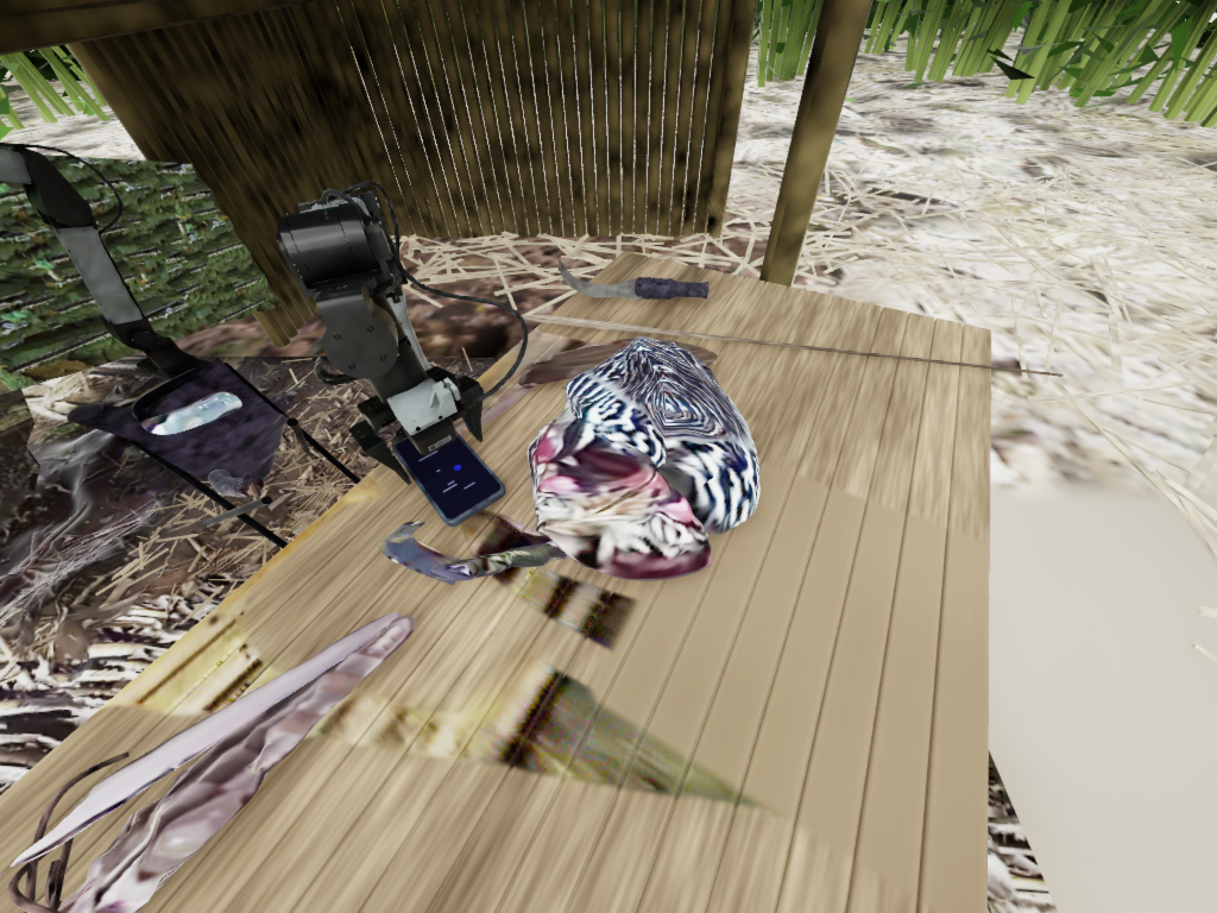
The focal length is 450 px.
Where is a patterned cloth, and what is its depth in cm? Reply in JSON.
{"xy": [669, 391], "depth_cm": 45.5}
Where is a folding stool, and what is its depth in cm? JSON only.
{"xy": [239, 457], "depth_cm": 94.4}
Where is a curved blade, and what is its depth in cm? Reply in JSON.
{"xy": [676, 289], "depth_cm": 81.3}
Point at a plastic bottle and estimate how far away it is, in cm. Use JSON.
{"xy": [193, 420], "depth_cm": 95.7}
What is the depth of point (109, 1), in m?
1.097
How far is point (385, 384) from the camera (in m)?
0.473
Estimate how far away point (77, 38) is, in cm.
103.6
